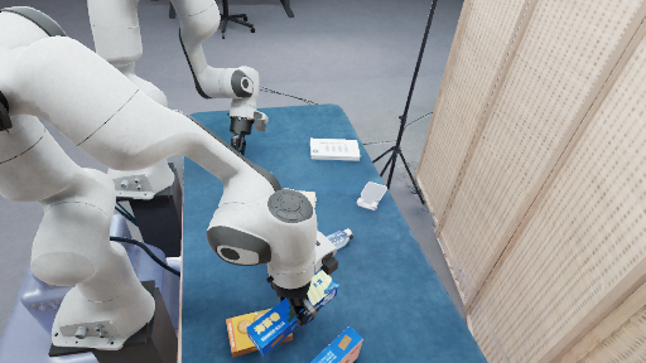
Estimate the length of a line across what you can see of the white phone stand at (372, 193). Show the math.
Real span ≈ 9.3 cm
Edge pixels: (364, 207), (378, 184)
Span in pixels = √((378 - 364)² + (207 - 184)²) = 27 px
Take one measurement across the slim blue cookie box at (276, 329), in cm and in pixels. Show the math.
Real span ≈ 6.5 cm
Edge pixels: (264, 313), (283, 339)
Span in pixels = √((283 - 264)² + (339 - 313)²) = 32 px
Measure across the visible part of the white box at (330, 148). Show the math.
Real span ≈ 19.9 cm
Edge pixels: (310, 148), (360, 150)
Span in pixels = √((360 - 310)² + (150 - 148)²) = 50 px
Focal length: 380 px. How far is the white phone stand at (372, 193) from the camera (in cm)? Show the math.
Depth = focal length × real span / span in pixels = 380 × 9.3 / 27 = 130.9 cm
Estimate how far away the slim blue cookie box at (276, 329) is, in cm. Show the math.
Depth = focal length × real span / span in pixels = 380 × 6.5 / 32 = 77.2 cm
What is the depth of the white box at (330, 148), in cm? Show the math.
Depth = focal length × real span / span in pixels = 380 × 19.9 / 50 = 151.2 cm
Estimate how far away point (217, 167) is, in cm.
65.0
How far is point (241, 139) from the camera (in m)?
1.30
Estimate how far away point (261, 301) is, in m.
1.01
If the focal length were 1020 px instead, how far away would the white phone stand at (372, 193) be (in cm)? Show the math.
Depth = focal length × real span / span in pixels = 1020 × 9.3 / 27 = 351.3 cm
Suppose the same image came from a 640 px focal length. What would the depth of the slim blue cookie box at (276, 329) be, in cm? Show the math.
Depth = focal length × real span / span in pixels = 640 × 6.5 / 32 = 130.0 cm
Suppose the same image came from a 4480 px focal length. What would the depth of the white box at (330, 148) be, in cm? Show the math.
Depth = focal length × real span / span in pixels = 4480 × 19.9 / 50 = 1783.0 cm
